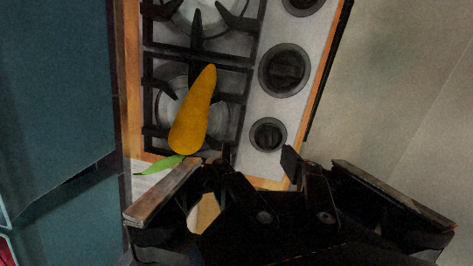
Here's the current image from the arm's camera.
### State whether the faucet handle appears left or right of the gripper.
Should be left.

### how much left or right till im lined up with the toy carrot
0.071m to the left to line up with the toy carrot.

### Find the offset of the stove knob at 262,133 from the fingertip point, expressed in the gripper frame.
The fingertips need to go 0.017m to the right, 0.002m up and 0.048m forward.

